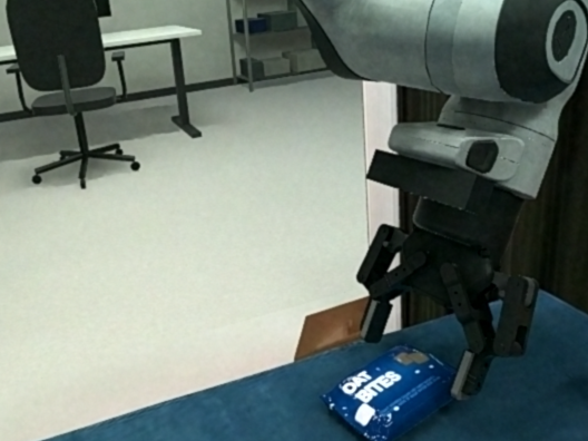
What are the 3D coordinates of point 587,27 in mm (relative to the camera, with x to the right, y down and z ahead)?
(195, -131, 400)

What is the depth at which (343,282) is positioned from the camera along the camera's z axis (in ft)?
6.877

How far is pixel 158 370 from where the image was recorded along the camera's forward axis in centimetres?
168.1

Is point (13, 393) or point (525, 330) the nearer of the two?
point (525, 330)

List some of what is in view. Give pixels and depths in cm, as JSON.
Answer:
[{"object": "blue snack packet", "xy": [398, 398], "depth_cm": 47.4}]

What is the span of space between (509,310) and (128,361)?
1484 millimetres

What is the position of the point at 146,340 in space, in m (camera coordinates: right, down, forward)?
(-0.476, 0.378, 1.815)

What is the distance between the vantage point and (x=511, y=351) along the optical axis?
43.9 cm

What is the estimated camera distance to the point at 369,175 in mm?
465

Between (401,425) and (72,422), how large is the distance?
4.225ft

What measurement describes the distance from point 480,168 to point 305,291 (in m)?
1.654

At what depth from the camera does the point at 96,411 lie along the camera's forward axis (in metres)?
1.532

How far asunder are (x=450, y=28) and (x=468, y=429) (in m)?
0.304

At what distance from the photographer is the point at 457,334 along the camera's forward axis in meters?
0.588

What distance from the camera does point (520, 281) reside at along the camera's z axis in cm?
43.8

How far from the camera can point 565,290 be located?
102.8 cm
